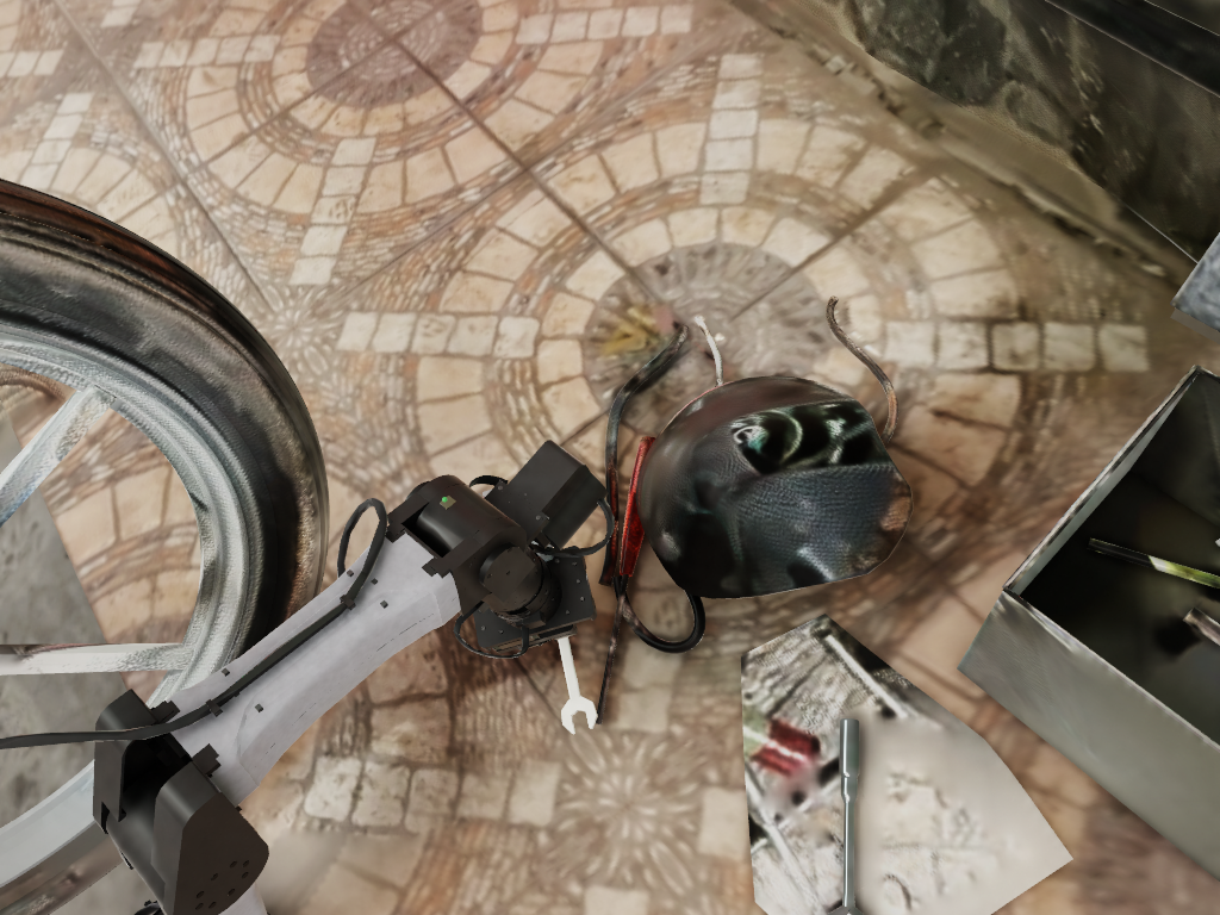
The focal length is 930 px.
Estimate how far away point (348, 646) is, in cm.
56.5
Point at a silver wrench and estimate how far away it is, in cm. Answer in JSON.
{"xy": [574, 702], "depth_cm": 83.6}
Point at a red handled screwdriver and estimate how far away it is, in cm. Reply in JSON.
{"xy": [634, 528], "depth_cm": 98.2}
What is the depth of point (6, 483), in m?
0.67
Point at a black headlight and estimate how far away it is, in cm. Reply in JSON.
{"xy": [732, 467], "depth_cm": 84.7}
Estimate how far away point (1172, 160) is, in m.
0.96
